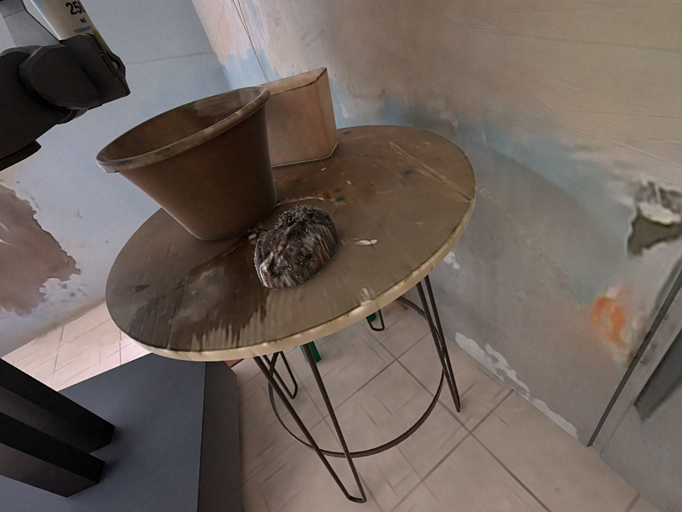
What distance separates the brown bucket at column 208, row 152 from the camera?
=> roughly 37.4 cm
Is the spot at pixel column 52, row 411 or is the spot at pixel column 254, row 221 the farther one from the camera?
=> the spot at pixel column 52, row 411
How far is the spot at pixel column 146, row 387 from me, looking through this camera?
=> roughly 95.7 cm
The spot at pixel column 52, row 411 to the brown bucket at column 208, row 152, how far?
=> roughly 78.6 cm
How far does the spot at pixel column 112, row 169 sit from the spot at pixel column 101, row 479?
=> roughly 83.4 cm
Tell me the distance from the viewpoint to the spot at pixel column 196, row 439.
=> roughly 79.2 cm
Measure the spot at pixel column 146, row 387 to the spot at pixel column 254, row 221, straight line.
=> roughly 79.7 cm
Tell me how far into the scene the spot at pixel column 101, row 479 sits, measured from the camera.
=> roughly 77.6 cm
